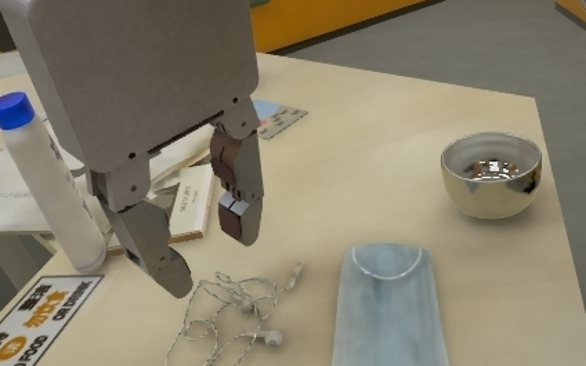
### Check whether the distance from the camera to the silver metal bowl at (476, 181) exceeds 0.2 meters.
Yep.

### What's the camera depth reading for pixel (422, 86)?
0.93 meters.

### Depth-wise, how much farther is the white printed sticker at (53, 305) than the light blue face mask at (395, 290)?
0.12 meters.

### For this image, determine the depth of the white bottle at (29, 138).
0.59 meters.

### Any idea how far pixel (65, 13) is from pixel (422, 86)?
0.70 meters.

